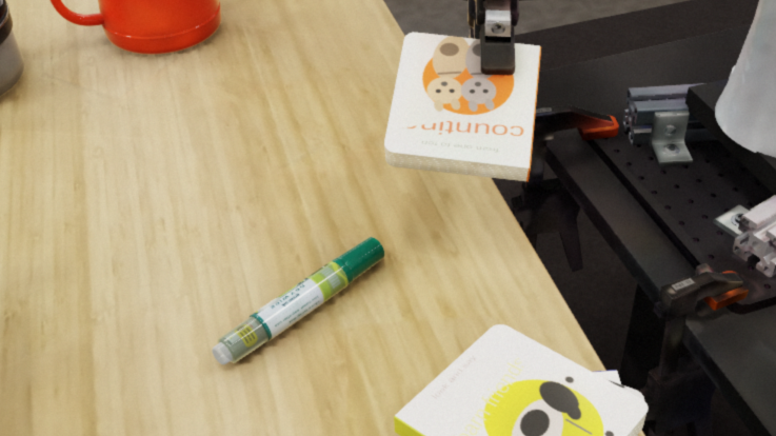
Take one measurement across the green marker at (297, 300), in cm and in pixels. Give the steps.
Physical size ≈ 9.9 cm
Opposite edges: (215, 358), (343, 269)
Size in the image = √((343 - 215)² + (358 - 269)²) = 156 px
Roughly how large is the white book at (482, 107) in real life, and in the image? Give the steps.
Physical size ≈ 8.9 cm
Opposite edges: (392, 98), (534, 113)
Size in the image = √((534 - 392)² + (113 - 98)²) = 143 px
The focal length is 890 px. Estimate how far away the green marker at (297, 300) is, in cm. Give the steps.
Depth = focal length × physical size / size in the image = 890 × 9.9 / 156 = 56.5 cm
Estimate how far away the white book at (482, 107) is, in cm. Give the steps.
Depth = focal length × physical size / size in the image = 890 × 8.9 / 143 = 55.4 cm
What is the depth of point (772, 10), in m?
0.760
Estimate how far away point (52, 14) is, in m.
0.873
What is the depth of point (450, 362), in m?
0.535
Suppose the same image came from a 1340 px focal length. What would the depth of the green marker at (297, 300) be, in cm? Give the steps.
Depth = focal length × physical size / size in the image = 1340 × 9.9 / 156 = 85.0 cm
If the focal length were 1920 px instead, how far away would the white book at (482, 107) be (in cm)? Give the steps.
Depth = focal length × physical size / size in the image = 1920 × 8.9 / 143 = 119.5 cm
